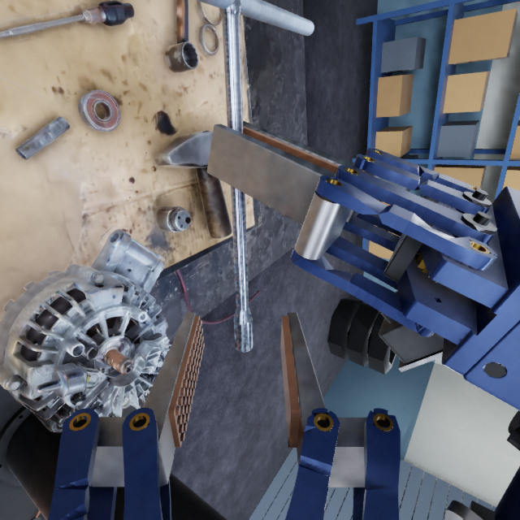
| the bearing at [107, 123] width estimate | 1.6 inches |
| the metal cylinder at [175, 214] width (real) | 1.3 inches |
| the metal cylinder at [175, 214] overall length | 1.8 inches |
